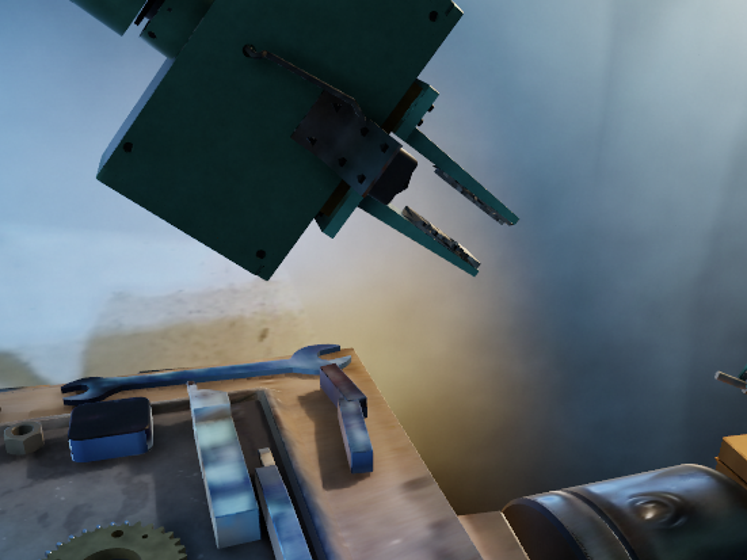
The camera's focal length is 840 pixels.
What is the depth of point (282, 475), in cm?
51.6
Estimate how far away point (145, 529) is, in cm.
45.6
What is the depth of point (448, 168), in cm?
40.1
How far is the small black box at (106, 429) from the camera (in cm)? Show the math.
Physical span ≈ 5.1 cm
Edge pixels: (68, 435), (152, 423)
Span in the image = √((152 - 68)² + (435 - 423)²) = 85 px
Depth = focal length × physical span / span in the image = 840 × 5.1 / 85 = 50.4 cm
